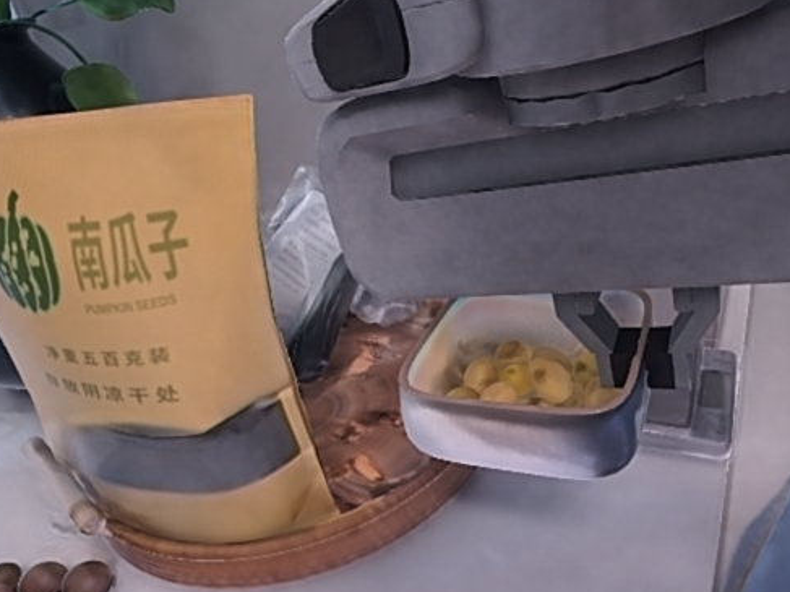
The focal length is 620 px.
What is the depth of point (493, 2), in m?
0.141
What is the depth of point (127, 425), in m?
0.281
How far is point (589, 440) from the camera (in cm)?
19.9
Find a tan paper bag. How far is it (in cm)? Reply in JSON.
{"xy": [140, 304], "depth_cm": 26.3}
